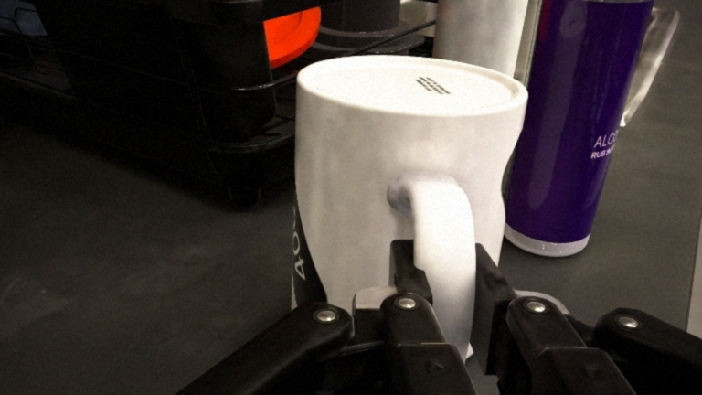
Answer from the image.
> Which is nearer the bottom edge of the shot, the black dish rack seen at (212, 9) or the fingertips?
The fingertips are closer to the bottom edge than the black dish rack seen at (212, 9).
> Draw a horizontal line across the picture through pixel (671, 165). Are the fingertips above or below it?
In the picture, the fingertips are below pixel (671, 165).
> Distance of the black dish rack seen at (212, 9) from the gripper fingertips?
The gap is 15.0 cm.
